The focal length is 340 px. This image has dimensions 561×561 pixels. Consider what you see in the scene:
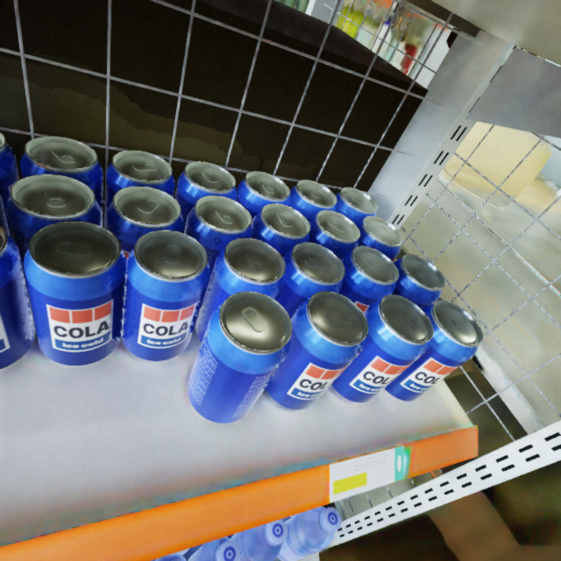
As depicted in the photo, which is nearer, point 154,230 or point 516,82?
point 154,230

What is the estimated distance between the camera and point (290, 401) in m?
0.314

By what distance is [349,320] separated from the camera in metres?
0.281

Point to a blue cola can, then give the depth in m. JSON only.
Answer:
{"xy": [181, 279], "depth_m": 0.247}

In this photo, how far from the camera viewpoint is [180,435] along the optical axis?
0.919ft

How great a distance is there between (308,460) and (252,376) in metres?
0.120

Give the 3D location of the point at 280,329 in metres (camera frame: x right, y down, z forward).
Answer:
(0.000, 0.035, 0.251)

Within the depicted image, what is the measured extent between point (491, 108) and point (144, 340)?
432mm

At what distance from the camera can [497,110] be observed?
374mm

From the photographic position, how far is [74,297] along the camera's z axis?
0.226m

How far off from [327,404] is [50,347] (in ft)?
0.825

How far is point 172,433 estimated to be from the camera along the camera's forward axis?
0.915 ft

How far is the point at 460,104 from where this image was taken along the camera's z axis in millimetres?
404

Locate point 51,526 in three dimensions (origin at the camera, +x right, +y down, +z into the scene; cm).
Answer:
(-14.4, 15.5, 21.7)

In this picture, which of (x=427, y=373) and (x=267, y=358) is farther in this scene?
(x=427, y=373)

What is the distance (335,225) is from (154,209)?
190mm

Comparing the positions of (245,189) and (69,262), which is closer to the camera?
(69,262)

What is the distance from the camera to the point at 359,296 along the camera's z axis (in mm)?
345
